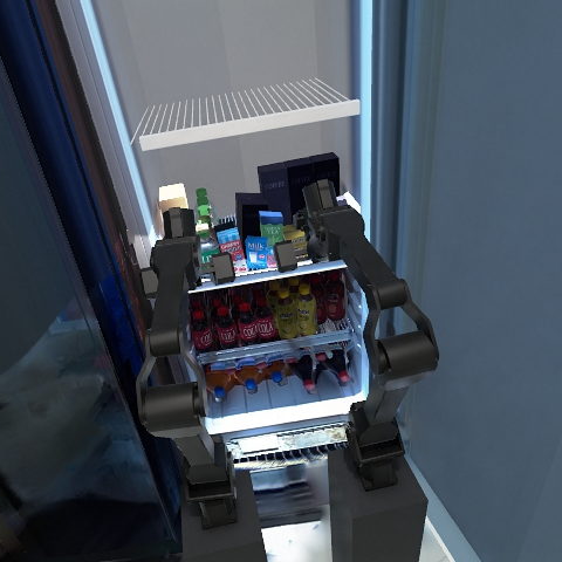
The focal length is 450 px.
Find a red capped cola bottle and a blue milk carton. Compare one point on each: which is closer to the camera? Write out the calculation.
Red capped cola bottle: pixel (249, 329), depth ≈ 117.2 cm
Blue milk carton: pixel (256, 259), depth ≈ 104.0 cm
Comparison: 104.0 < 117.2
Answer: blue milk carton
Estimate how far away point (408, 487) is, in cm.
81.4
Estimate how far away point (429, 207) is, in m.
0.761
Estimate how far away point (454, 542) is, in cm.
92.6
